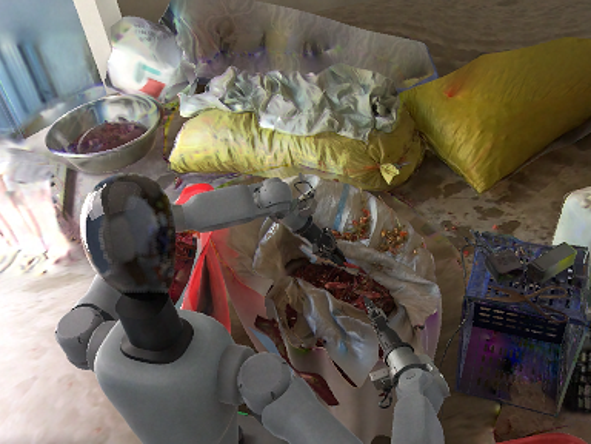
Measured from the camera, the blue plastic crate at 474,343 is 2.0m away.
Out of the grey power adapter at 540,267 and the yellow sack at 203,151, closest to the camera is the grey power adapter.
The estimated depth of the point at 471,376 from the camera is 1.9m.
The estimated depth of the crumpled whitish sheet at 353,88 from the camera is 2.8m.
Judging by eye, the metal bowl at 130,151 is 3.0m from the camera.
Of the point at 560,247 and the point at 499,142, the one sitting further away is the point at 499,142.
The scene depth at the point at 525,384 is 1.8m.
